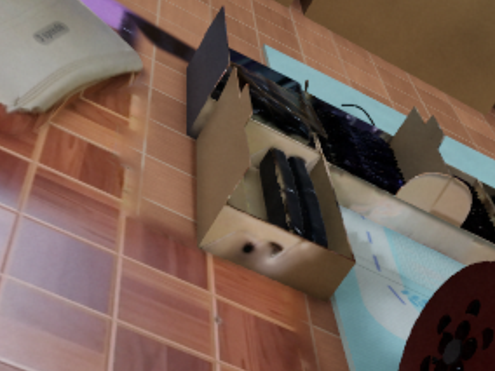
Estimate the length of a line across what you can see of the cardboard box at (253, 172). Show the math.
True size: about 18.8 cm
Endpoints: (197, 148), (339, 209)
Size in the image = sqrt((339 - 197)^2 + (209 - 148)^2) = 155 px
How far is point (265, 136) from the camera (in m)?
1.186
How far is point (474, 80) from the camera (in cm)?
208.4
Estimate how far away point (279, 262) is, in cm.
98.0
